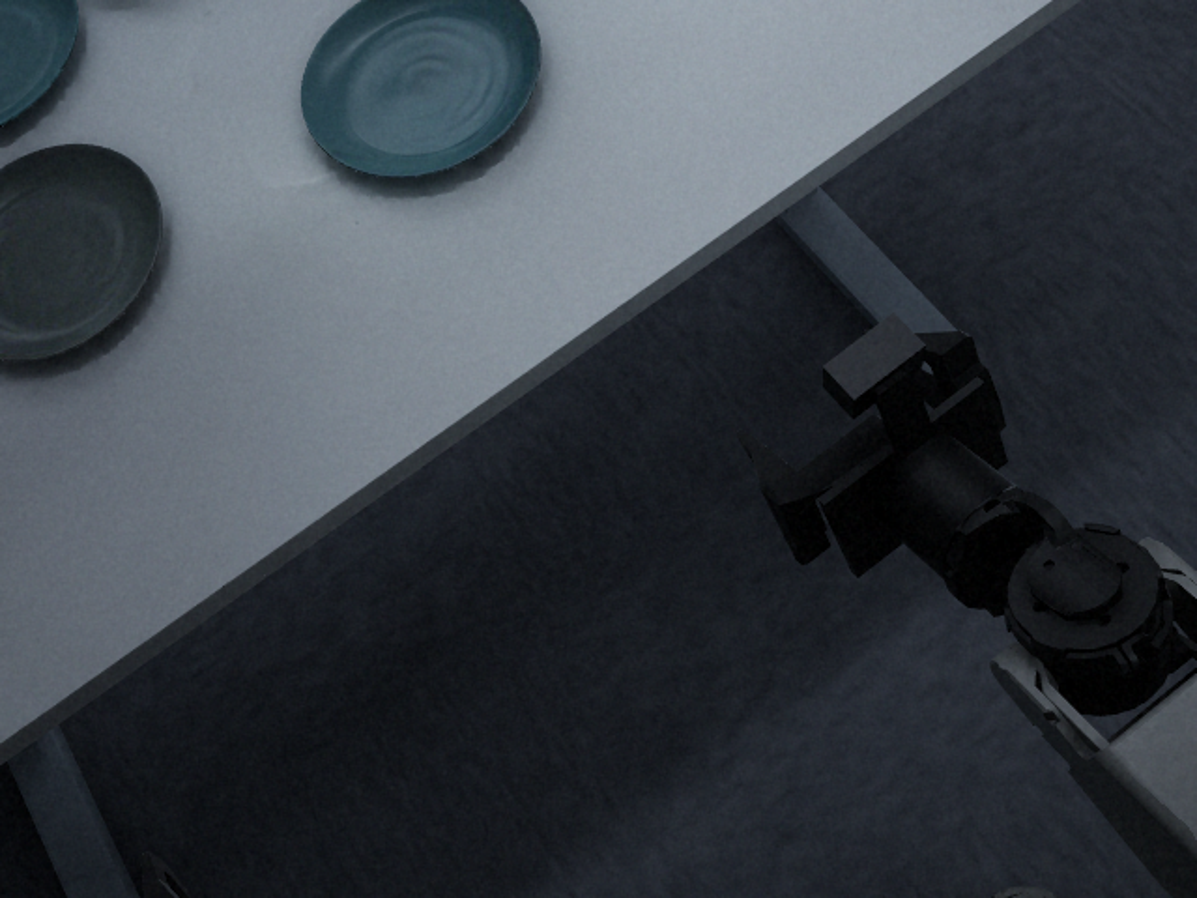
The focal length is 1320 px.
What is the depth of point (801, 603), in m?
1.565
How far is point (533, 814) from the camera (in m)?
1.528
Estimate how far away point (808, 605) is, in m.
1.563
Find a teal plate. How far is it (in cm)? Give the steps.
Position in the image: (427, 60)
Edge pixels: (301, 88), (534, 88)
Apparent size = 534 - 301 = 233 px
True size ≈ 18.1 cm
Distance = focal length · true size / apparent size = 1320 · 18.1 / 233 = 102.5 cm
